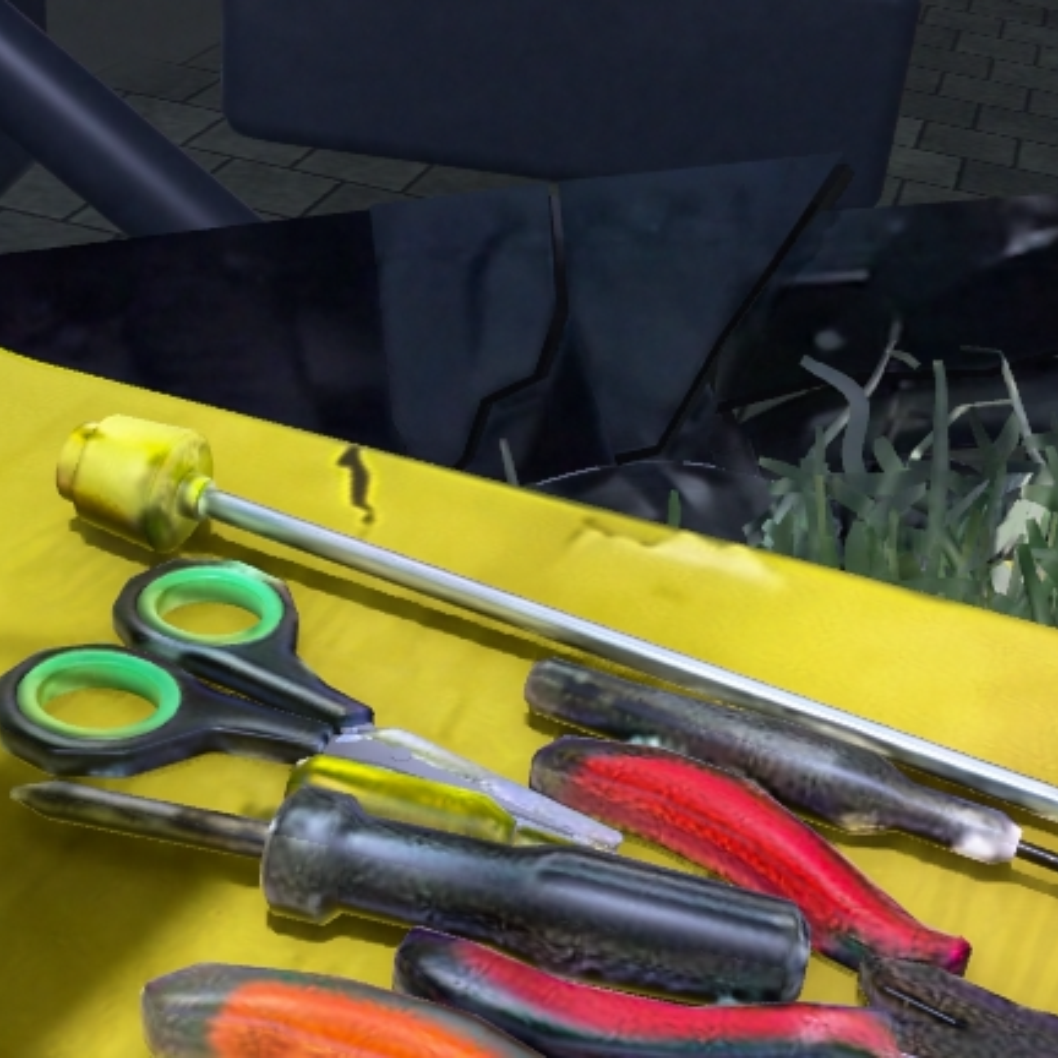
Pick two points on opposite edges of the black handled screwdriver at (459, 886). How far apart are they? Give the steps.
Actual size ≈ 14.1 cm
Endpoints: (12, 786), (808, 965)
Apparent size = √((808 - 12)² + (965 - 786)²) = 816 px
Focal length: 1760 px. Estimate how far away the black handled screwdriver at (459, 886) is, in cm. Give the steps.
Depth = focal length · actual size / apparent size = 1760 · 14.1 / 816 = 30.4 cm
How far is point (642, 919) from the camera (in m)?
0.286
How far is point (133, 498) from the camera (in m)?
0.377
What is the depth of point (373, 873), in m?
0.292
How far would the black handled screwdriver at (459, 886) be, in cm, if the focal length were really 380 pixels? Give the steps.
Depth = focal length · actual size / apparent size = 380 · 14.1 / 816 = 6.6 cm
